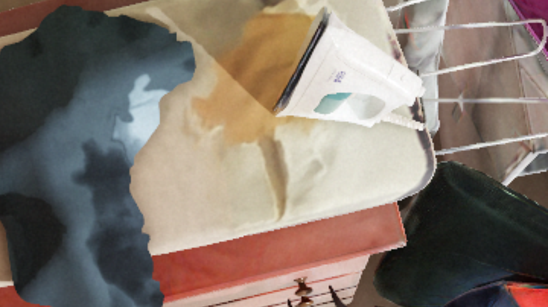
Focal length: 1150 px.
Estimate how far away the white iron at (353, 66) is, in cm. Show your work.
True span ~ 13.0 cm
Opposite edges: (294, 60), (413, 73)
Span in the image = sqrt((413 - 294)**2 + (73 - 60)**2) = 120 px
Distance = focal length * true span / span in the image = 1150 * 13.0 / 120 = 124.6 cm
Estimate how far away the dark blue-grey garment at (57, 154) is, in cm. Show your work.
True span ~ 37.2 cm
Opposite edges: (38, 303), (77, 6)
Span in the image = sqrt((77 - 38)**2 + (303 - 6)**2) = 300 px
Distance = focal length * true span / span in the image = 1150 * 37.2 / 300 = 142.6 cm
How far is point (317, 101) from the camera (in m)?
1.28
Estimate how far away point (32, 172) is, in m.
1.35
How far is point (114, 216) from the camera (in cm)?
135.9
